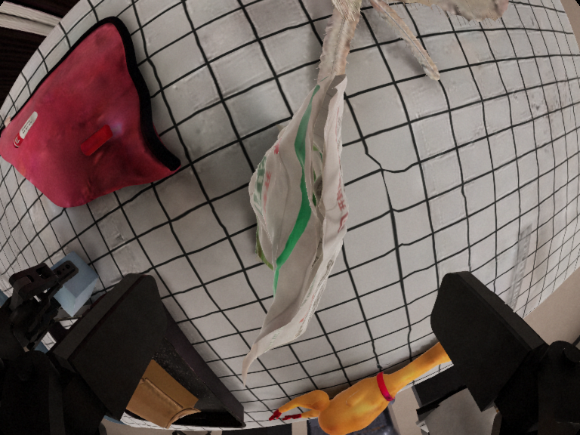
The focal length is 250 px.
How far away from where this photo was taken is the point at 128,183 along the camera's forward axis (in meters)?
0.191

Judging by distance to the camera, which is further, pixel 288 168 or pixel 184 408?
pixel 184 408

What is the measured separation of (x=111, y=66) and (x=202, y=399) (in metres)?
0.474

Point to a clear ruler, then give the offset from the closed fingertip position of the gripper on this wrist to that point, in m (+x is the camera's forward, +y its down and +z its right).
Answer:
(517, 266), offset (0.167, 0.045, 0.316)

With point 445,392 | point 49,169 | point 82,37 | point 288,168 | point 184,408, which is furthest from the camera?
point 445,392

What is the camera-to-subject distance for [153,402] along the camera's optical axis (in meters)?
0.250

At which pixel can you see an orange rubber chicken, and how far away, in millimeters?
(364, 411), 250 millimeters

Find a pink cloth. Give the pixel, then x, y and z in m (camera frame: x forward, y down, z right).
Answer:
(64,108), at (0.162, -0.113, -0.233)

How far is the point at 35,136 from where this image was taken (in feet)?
0.547

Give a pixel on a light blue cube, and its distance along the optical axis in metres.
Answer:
[78,294], 0.199 metres

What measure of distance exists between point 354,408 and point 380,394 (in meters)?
0.040

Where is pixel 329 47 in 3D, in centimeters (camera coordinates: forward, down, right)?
(15.1, -12.4, 2.9)

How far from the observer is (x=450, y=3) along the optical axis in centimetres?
8.4

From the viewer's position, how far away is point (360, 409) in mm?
252

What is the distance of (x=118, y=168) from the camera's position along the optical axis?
0.186 meters

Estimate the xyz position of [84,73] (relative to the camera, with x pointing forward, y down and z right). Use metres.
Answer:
(0.153, -0.141, -0.202)

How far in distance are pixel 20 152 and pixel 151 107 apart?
0.759 feet

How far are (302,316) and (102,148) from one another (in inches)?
9.28

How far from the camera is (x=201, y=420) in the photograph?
12.31 inches

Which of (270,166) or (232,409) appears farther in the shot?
(232,409)

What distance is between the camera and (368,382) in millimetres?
278
